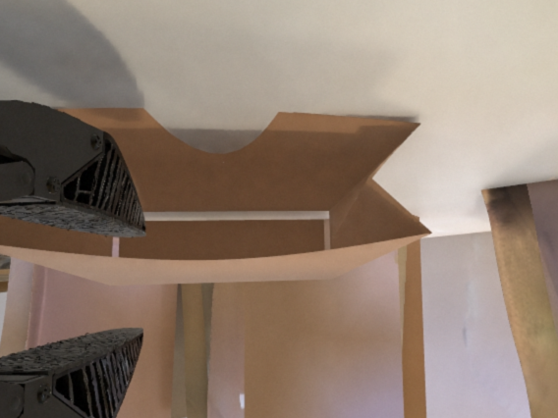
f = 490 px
For this frame, decide whether the end effector is aligned with the standing brown paper bag at 316,178 to within 2 inches.
No
For this frame, decide whether the end effector is aligned with point 377,161 to within 2 inches.
No
How would you describe where point 62,315 is, relative to the fingers, on all three gripper axes, in inches?
10.2 inches left, 1.8 inches down and 14.0 inches forward, gripper frame.
